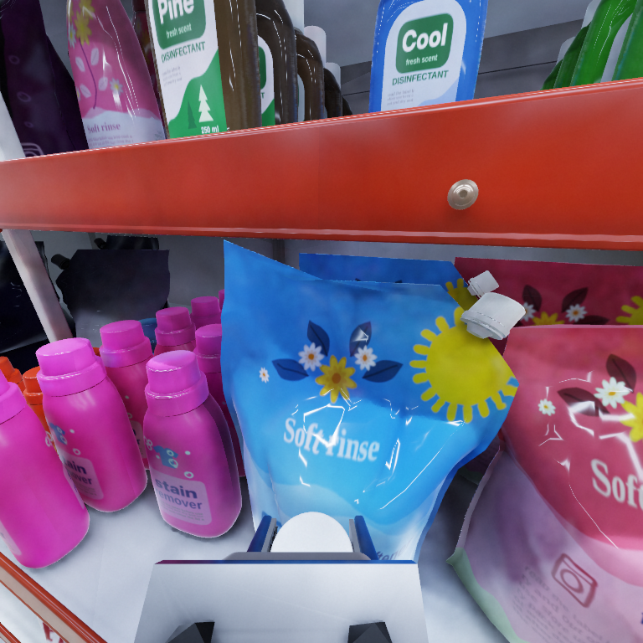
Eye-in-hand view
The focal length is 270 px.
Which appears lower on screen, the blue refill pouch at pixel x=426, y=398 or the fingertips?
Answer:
the fingertips
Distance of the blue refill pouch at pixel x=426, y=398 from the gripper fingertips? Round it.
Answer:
9 cm
